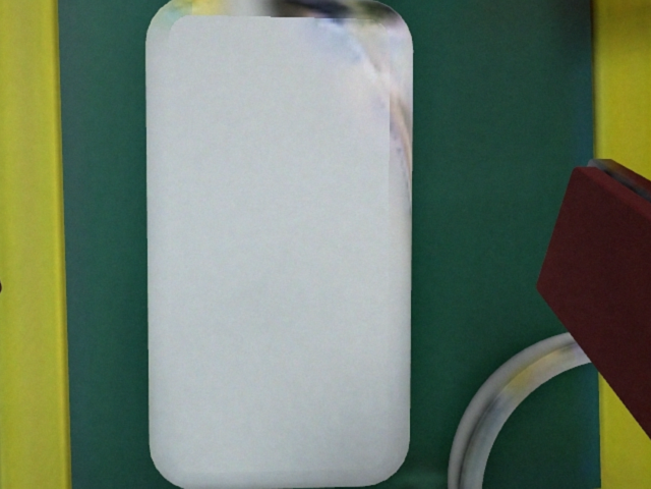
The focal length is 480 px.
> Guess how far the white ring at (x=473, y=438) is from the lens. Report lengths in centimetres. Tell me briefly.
Roughly 13.5 centimeters from the viewpoint.
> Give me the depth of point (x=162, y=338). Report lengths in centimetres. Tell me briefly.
10.8 centimeters or so.
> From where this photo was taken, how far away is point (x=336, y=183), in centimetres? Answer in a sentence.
That's 10.9 centimeters.
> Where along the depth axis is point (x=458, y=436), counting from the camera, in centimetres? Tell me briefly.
Roughly 14.3 centimeters.
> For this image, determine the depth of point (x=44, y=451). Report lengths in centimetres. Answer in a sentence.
That's 13.7 centimeters.
